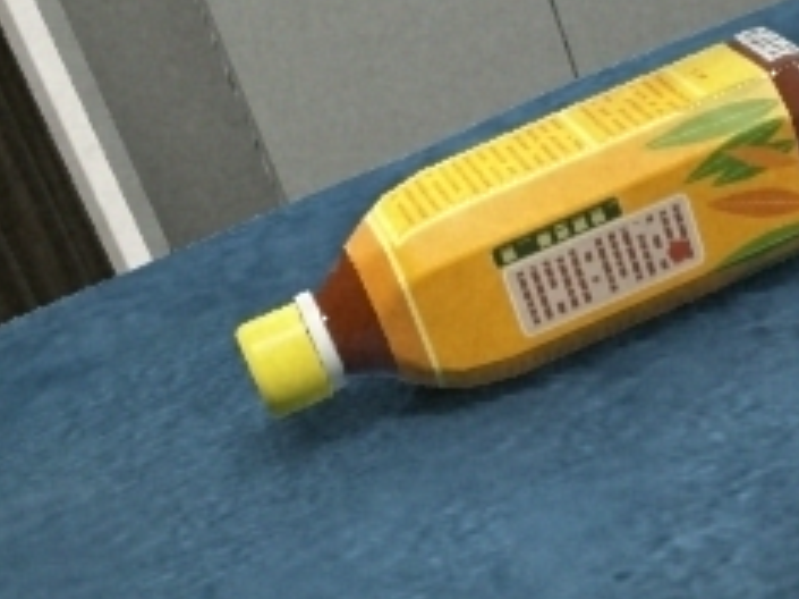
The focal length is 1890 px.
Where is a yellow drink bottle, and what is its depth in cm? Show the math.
Position in the image: (494, 294)
Edge pixels: (533, 122), (623, 329)
Span in pixels = sqrt((623 - 533)**2 + (329 - 122)**2) = 226 px
Physical span ~ 7.4 cm
Distance = focal length * physical span / span in pixels = 1890 * 7.4 / 226 = 61.9 cm
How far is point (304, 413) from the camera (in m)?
0.645
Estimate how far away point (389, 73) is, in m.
2.315
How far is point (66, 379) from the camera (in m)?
0.733
